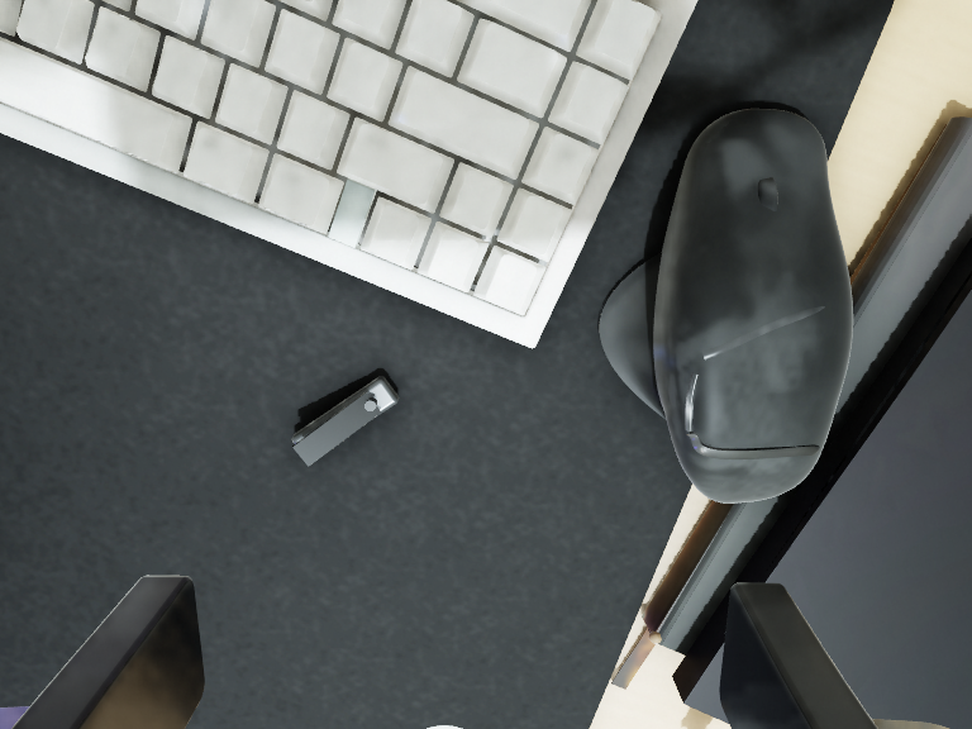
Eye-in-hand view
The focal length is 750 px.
Right now, the dark grey computer mouse located at [741, 363] is 13.0 cm from the gripper tips.
In the gripper's forward direction, the gap from the tips to the nail clipper located at [323, 429] measures 13.2 cm.
The forward distance from the fingertips along the tool axis to the surface at [413, 376] is 14.7 cm.
The left-right offset of the nail clipper located at [323, 429] with respect to the end effector is 5.2 cm to the left.
To reach the surface at [413, 376], the hand has to go left.
